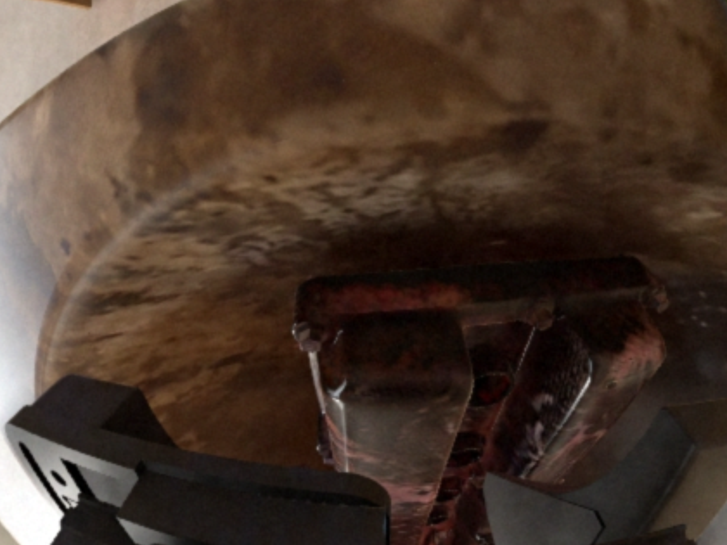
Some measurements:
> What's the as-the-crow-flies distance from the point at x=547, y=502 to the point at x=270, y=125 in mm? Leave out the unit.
117
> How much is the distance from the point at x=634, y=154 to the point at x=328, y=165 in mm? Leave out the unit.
90
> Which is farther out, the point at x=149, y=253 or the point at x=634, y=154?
point at x=149, y=253
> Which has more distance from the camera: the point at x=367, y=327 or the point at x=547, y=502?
point at x=367, y=327
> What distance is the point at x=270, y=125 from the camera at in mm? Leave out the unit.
91
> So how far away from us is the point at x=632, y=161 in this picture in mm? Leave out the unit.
95
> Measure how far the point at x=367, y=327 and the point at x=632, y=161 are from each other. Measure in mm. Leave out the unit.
114
